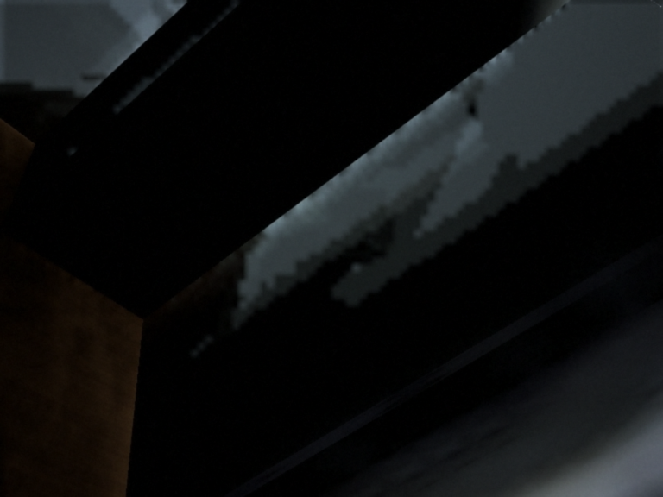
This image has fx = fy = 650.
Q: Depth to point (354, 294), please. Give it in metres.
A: approximately 2.11 m
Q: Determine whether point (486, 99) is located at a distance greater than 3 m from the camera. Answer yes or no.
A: no
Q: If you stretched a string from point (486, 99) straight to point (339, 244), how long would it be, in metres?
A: approximately 0.72 m
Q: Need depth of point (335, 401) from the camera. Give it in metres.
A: approximately 1.89 m
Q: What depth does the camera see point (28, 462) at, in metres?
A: approximately 2.03 m
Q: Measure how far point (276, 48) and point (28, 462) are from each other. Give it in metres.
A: approximately 1.56 m
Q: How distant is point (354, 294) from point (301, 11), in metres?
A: approximately 0.95 m
